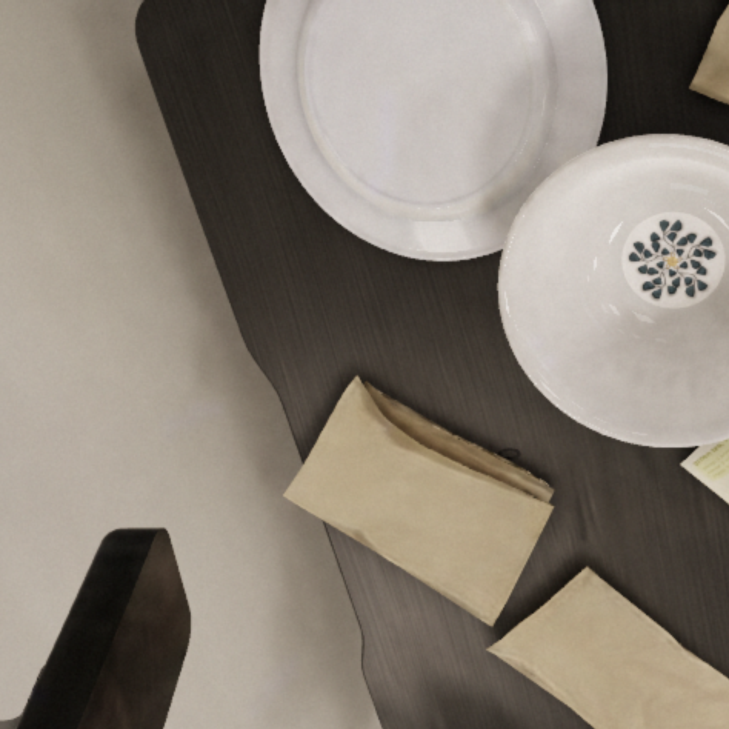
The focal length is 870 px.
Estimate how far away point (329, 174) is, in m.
0.479
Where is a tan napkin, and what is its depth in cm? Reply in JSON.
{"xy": [611, 643], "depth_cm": 55.0}
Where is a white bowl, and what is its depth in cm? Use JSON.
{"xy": [623, 317], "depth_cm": 45.1}
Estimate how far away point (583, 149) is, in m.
0.429
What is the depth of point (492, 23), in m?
0.409
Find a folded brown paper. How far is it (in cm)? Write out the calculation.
Position in the image: (482, 540)
Endpoints: (320, 436), (527, 559)
Size in the image = sqrt((527 - 320)**2 + (559 - 436)**2) = 241 px
Actual size ~ 15.0 cm
Distance = focal length * actual size / size in the image = 870 * 15.0 / 241 = 54.1 cm
